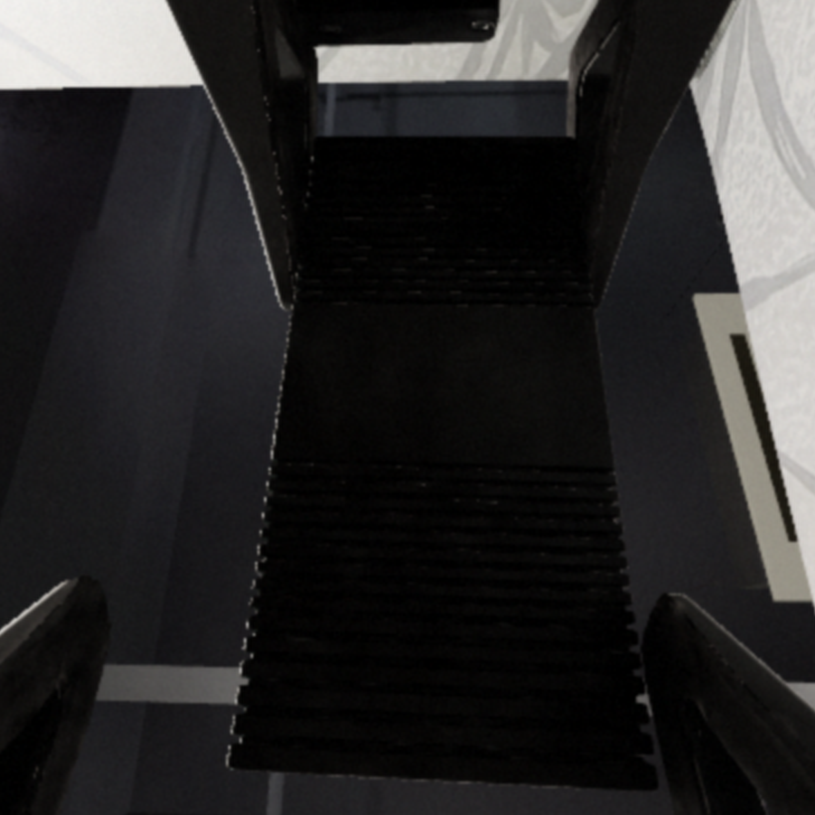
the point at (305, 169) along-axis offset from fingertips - 4.0 inches
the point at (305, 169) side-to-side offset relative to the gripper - left 0.8 inches
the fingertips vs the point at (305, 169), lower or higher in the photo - lower
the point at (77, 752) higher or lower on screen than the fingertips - lower
